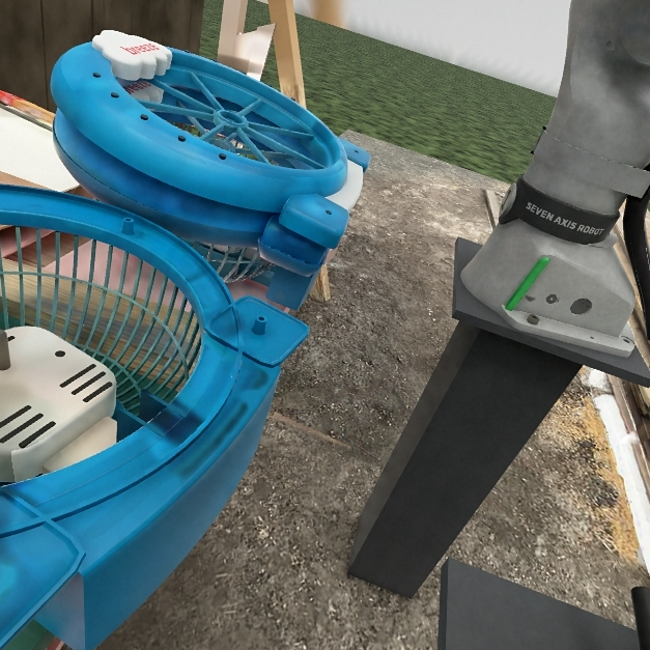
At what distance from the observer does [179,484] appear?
0.706ft

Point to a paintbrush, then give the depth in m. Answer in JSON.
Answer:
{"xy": [36, 109], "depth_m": 0.695}

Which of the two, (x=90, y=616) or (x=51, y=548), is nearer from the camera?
(x=51, y=548)

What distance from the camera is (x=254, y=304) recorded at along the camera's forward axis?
0.34 m

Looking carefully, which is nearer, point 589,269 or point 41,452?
point 41,452

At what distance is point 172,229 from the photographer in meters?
0.41

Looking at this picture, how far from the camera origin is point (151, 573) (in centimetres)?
23.4

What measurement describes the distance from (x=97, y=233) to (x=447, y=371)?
531mm

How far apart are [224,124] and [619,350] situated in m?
0.51

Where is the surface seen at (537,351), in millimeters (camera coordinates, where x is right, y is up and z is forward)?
(273, -35, 627)

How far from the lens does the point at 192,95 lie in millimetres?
553

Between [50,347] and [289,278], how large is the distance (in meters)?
0.23

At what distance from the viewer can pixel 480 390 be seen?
67.7 centimetres

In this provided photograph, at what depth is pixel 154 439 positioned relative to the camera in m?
0.23

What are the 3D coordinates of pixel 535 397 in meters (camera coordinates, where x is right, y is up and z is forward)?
(0.285, -0.098, 0.662)

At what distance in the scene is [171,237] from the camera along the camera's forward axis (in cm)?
37.4

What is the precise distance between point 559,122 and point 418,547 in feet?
2.36
